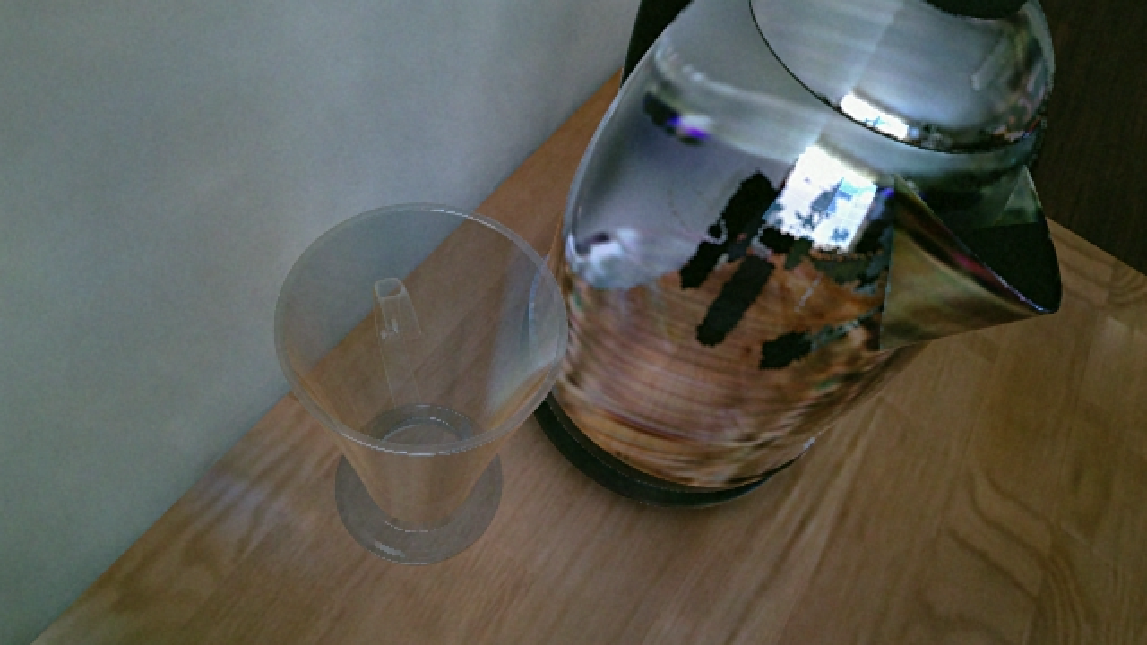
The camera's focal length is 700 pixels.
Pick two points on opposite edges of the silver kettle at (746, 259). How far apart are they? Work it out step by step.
True size ~ 12.9 cm
Edges: (566, 195), (955, 335)
Size in pixels = sqrt((955 - 566)**2 + (335 - 195)**2) = 413 px
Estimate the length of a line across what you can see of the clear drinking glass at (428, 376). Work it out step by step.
True size ~ 6.7 cm
Edges: (317, 421), (567, 321)
Size in pixels = sqrt((567 - 317)**2 + (421 - 321)**2) = 269 px
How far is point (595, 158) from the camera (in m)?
0.235
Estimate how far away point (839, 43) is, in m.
0.164
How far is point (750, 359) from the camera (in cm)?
21.3
